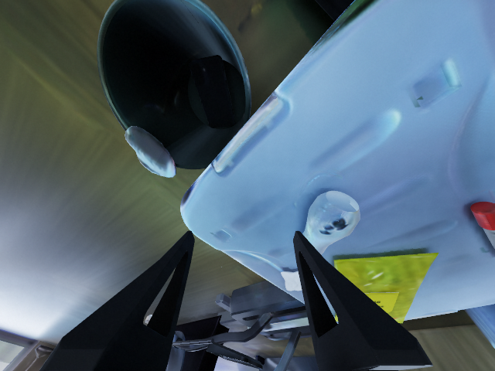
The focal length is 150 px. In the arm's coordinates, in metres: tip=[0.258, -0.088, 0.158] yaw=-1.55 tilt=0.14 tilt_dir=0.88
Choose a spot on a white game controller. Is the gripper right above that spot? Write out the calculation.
White game controller: at (335, 209)
Going straight down, the gripper lands at: (252, 179)
Gap right in the picture ≈ 0.095 m
Gap up in the picture ≈ -0.007 m
Picture right, in the arm's axes = (cos(yaw), sin(yaw)) = (cos(-1.55), sin(-1.55)) = (0.021, -1.000)
Picture up, in the arm's axes = (-sin(yaw), cos(yaw)) = (1.000, 0.021)
Move = gap right · picture right + gap up · picture up = 0.095 · (0.021, -1.000) + (-0.007) · (1.000, 0.021) = (-0.005, -0.095) m
Goal = tip + move = (0.258, -0.088) + (-0.005, -0.095) = (0.253, -0.183) m
Length of the move = √((-0.005)² + (-0.095)²) = 0.095 m
Lined up (within 0.02 m)? 0.095 ≥ 0.02, so no
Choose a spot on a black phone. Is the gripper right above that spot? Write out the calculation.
Black phone: at (200, 68)
Going straight down, the gripper lands at: (252, 179)
Gap right in the picture ≈ -0.157 m
Gap up in the picture ≈ 0.158 m
Picture right, in the arm's axes = (cos(yaw), sin(yaw)) = (cos(-1.55), sin(-1.55)) = (0.021, -1.000)
Picture up, in the arm's axes = (-sin(yaw), cos(yaw)) = (1.000, 0.021)
Move = gap right · picture right + gap up · picture up = -0.157 · (0.021, -1.000) + 0.158 · (1.000, 0.021) = (0.155, 0.160) m
Goal = tip + move = (0.258, -0.088) + (0.155, 0.160) = (0.413, 0.072) m
Length of the move = √(0.155² + 0.160²) = 0.223 m
Lined up (within 0.02 m)? 0.223 ≥ 0.02, so no
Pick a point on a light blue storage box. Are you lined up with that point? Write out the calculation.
Light blue storage box: at (247, 127)
Going straight down, the gripper lands at: (252, 179)
Gap right in the picture ≈ -0.008 m
Gap up in the picture ≈ 0.068 m
Picture right, in the arm's axes = (cos(yaw), sin(yaw)) = (cos(-1.55), sin(-1.55)) = (0.021, -1.000)
Picture up, in the arm's axes = (-sin(yaw), cos(yaw)) = (1.000, 0.021)
Move = gap right · picture right + gap up · picture up = -0.008 · (0.021, -1.000) + 0.068 · (1.000, 0.021) = (0.068, 0.009) m
Goal = tip + move = (0.258, -0.088) + (0.068, 0.009) = (0.326, -0.079) m
Length of the move = √(0.068² + 0.009²) = 0.069 m
Lined up (within 0.02 m)? 0.069 ≥ 0.02, so no
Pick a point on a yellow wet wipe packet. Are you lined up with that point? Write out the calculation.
Yellow wet wipe packet: at (370, 276)
Going straight down, the gripper lands at: (252, 179)
Gap right in the picture ≈ 0.209 m
Gap up in the picture ≈ -0.171 m
Picture right, in the arm's axes = (cos(yaw), sin(yaw)) = (cos(-1.55), sin(-1.55)) = (0.021, -1.000)
Picture up, in the arm's axes = (-sin(yaw), cos(yaw)) = (1.000, 0.021)
Move = gap right · picture right + gap up · picture up = 0.209 · (0.021, -1.000) + (-0.171) · (1.000, 0.021) = (-0.167, -0.213) m
Goal = tip + move = (0.258, -0.088) + (-0.167, -0.213) = (0.091, -0.301) m
Length of the move = √((-0.167)² + (-0.213)²) = 0.271 m
Lined up (within 0.02 m)? 0.271 ≥ 0.02, so no
